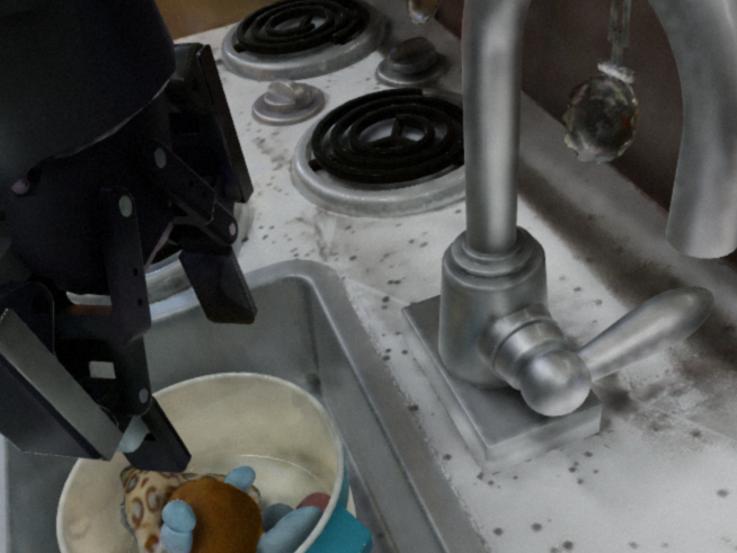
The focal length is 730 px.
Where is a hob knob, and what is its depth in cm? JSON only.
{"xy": [280, 99], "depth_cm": 50.7}
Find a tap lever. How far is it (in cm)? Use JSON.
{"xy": [530, 350], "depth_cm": 26.2}
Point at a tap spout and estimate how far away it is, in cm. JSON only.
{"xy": [719, 189], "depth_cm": 16.8}
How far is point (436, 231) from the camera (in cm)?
40.1
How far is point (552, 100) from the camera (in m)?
0.470
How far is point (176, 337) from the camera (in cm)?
38.7
